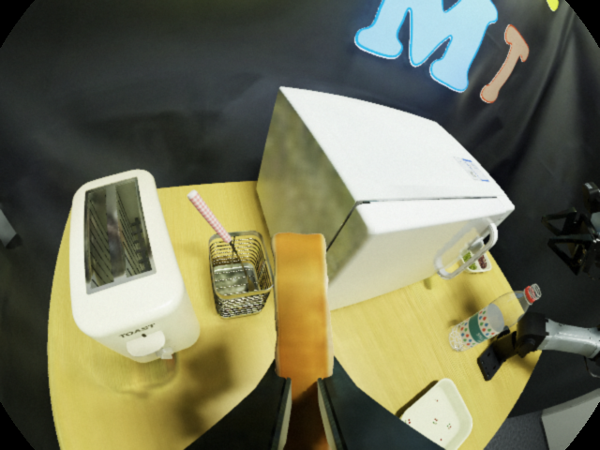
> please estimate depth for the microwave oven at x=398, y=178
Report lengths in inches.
9.7in
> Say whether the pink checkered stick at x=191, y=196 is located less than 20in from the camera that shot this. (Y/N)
Y
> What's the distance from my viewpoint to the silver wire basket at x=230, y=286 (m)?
0.367m
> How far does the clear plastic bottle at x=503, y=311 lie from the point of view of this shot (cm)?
28.9cm
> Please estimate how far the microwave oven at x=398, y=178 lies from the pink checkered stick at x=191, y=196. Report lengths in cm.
24.0cm
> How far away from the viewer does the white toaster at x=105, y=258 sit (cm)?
24.7cm
